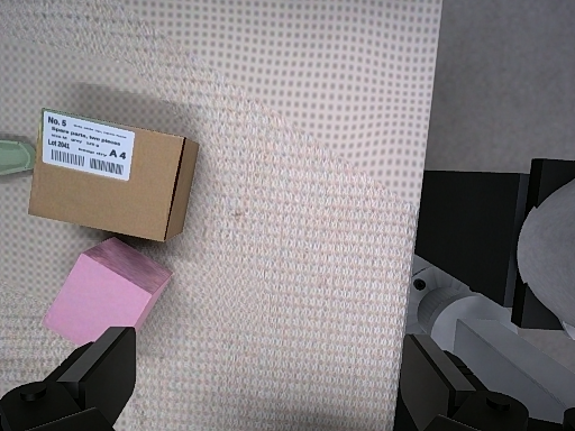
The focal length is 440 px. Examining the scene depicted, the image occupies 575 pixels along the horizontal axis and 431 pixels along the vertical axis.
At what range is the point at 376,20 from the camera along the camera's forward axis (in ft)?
1.378

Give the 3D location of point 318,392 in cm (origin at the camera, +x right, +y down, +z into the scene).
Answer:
(3.2, 18.4, 46.0)

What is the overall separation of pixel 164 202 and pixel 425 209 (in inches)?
18.30

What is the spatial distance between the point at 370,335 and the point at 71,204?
309mm

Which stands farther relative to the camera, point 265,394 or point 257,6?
point 265,394

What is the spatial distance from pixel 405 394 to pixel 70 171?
327mm

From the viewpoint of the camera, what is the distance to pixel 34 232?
0.429m

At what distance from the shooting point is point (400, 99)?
42.9 centimetres

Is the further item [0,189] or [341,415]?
[341,415]

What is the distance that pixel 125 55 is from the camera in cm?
41.4

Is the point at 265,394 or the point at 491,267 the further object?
the point at 491,267

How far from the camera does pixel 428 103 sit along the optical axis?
43.1 cm

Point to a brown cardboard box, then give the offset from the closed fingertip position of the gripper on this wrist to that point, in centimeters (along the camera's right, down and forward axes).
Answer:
(120, 171), offset (-13.3, -8.2, 21.9)

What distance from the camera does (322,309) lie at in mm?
450

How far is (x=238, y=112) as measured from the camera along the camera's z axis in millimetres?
424

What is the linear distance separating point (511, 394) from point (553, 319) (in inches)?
10.14

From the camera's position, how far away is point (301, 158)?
0.432 m

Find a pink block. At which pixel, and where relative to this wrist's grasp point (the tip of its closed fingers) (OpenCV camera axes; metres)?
(82, 312), offset (-0.166, 0.036, 0.222)

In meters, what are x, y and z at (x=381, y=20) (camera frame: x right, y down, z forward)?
(0.089, -0.186, 0.420)
